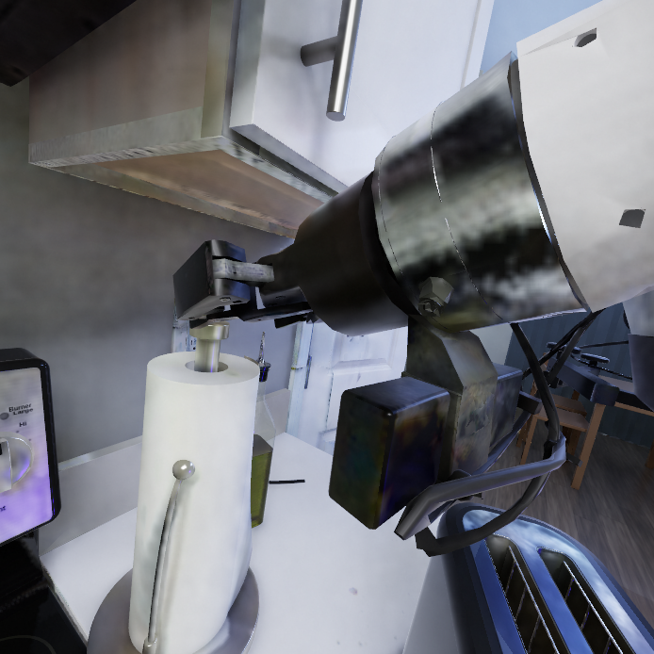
Q: Camera-to-spot at pixel (316, 98) range in centimetres?
A: 21.4 centimetres
Q: How far from the camera would you say the paper towel holder near (226, 650) is in centimetres?
A: 32.1 centimetres
Q: Tell me the distance from the viewpoint to the spot at pixel (352, 204). (in centimetres)
A: 13.0 centimetres
Q: How much larger is the depth of the spot at pixel (256, 45) than that of the spot at pixel (617, 195) in centimetres?
A: 9.8 centimetres
Q: whats closer to the camera the spot at pixel (399, 95) or the spot at pixel (176, 48)
A: The spot at pixel (176, 48)
